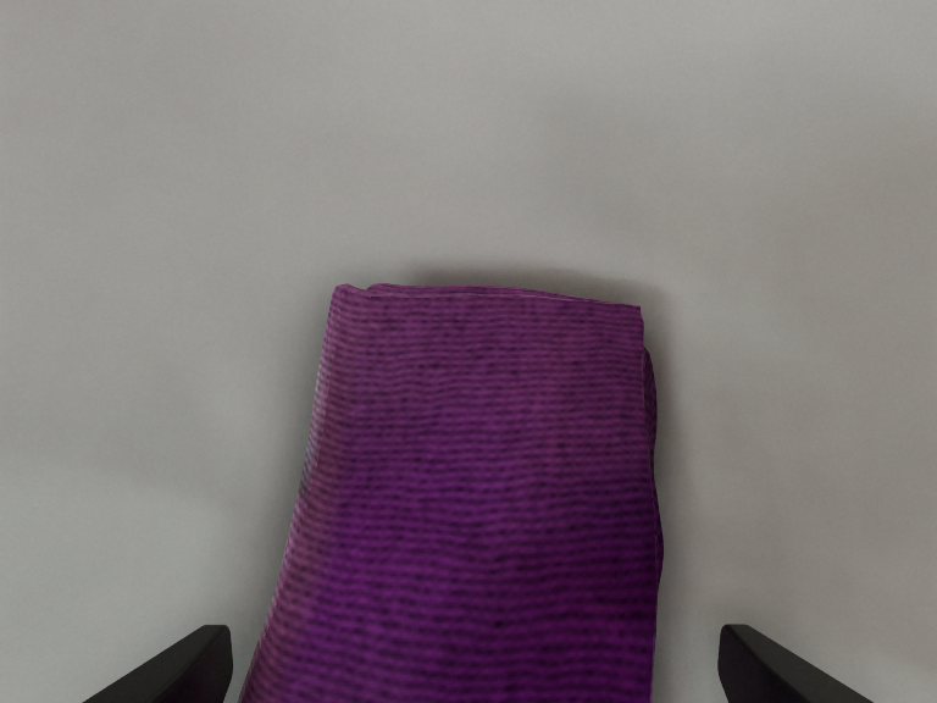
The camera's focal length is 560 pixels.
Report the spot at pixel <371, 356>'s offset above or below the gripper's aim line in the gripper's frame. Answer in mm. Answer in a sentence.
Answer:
It's 49 millimetres up.
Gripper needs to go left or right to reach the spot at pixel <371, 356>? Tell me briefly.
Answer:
Left, no doubt.
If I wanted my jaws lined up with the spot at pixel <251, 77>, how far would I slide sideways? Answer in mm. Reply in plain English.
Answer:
Roughly 61 millimetres to the left for the spot at pixel <251, 77>.
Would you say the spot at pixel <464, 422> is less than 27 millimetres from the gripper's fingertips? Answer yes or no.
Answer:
no
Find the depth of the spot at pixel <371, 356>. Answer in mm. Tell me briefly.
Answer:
110 millimetres or so.
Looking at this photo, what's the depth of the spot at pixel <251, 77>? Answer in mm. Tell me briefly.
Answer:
Depth: 155 millimetres.
